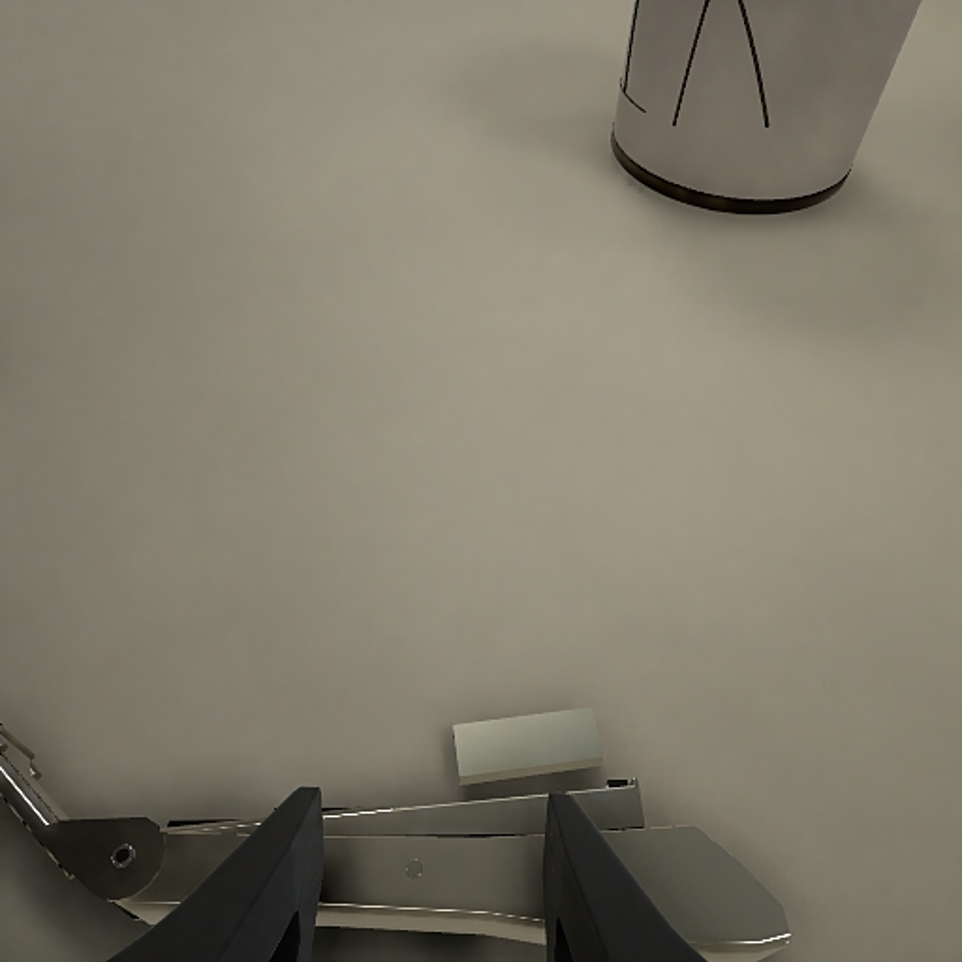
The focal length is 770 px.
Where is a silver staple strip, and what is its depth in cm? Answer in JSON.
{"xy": [527, 750], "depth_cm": 13.2}
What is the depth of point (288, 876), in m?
0.085
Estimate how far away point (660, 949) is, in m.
0.067
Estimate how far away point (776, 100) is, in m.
0.222
